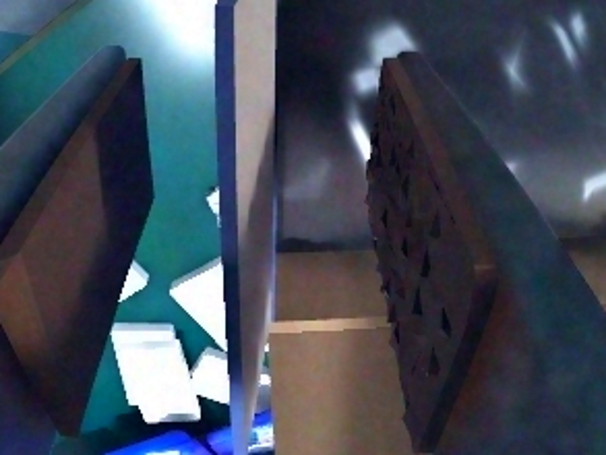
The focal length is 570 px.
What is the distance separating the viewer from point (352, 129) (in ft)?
0.309

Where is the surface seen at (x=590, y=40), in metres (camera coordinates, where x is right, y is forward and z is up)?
(0.051, 0.089, 0.032)

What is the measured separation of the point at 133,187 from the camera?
0.077 meters

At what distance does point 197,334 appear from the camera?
584 mm

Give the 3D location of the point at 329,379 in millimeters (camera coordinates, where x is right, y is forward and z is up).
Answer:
(5, 95, -26)

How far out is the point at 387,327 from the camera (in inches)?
4.00

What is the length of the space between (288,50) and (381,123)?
26 mm

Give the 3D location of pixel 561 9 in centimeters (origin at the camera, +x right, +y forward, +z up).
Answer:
(4.4, 8.5, 3.6)

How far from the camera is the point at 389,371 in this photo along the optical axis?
0.096 metres

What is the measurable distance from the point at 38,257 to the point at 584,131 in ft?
0.300

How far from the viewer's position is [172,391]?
23.08 inches

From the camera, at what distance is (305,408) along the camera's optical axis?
9.2 cm

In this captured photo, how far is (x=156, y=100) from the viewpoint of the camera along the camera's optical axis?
442mm

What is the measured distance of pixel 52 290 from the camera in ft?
0.158
